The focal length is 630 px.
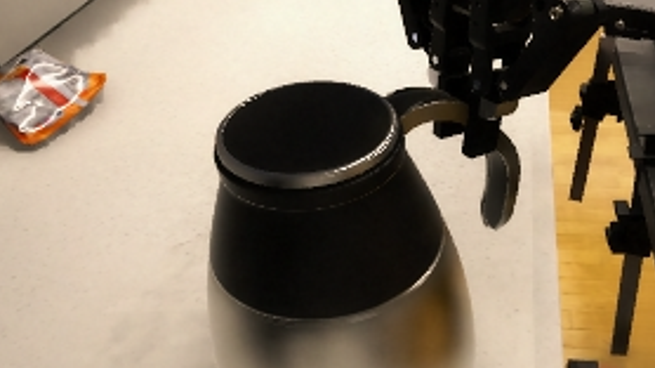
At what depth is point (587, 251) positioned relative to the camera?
1611 mm

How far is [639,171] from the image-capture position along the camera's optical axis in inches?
19.51

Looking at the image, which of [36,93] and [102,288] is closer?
[102,288]

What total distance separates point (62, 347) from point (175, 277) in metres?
0.086

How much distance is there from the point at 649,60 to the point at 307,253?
21.01 inches

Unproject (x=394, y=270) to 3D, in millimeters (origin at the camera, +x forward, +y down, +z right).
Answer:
(281, 39, 31)

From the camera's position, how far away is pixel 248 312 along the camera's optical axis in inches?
11.59

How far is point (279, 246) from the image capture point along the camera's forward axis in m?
0.274

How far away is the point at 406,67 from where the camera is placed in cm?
74.8

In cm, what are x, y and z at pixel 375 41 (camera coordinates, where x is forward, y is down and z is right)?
(81.1, -17.7, 6.6)

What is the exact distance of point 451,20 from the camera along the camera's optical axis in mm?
322

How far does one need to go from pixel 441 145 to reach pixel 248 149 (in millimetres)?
365

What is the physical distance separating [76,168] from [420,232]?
0.452 m

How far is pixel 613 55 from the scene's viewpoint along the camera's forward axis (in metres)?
0.669

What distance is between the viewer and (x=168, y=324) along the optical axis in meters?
0.475
